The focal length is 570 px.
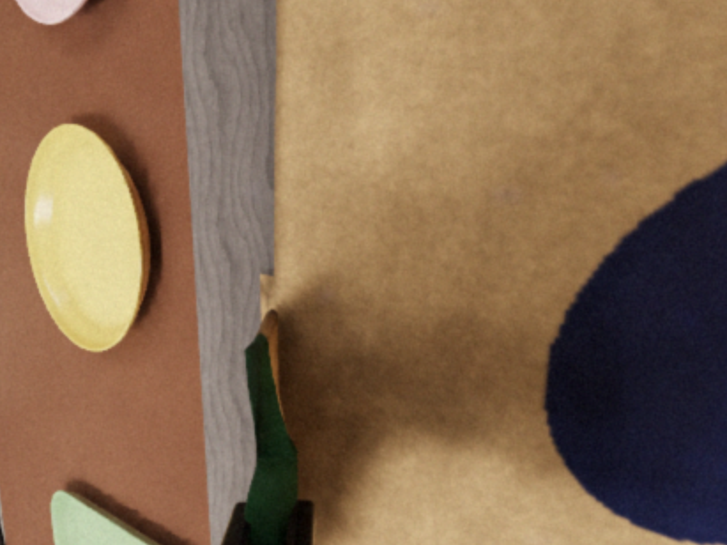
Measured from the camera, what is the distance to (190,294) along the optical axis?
0.413m

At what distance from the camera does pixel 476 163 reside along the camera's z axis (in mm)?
151

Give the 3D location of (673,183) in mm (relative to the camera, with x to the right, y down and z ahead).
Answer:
(65, -19, 126)

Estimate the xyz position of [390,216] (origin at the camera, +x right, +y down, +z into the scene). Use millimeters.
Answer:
(7, -16, 168)

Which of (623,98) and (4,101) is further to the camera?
(4,101)

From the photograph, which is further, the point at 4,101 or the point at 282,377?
the point at 4,101

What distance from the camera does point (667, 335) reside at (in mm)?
130

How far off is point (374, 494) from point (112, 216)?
14.10 inches

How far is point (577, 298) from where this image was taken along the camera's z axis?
0.461ft

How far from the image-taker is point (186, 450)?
443 mm

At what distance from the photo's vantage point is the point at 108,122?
0.445 metres

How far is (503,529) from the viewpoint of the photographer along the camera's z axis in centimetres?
16.0

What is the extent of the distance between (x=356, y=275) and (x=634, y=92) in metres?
0.088

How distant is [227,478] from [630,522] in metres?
0.160

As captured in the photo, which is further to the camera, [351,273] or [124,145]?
[124,145]

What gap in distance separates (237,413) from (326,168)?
11.0 centimetres

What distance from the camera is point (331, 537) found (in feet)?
0.658

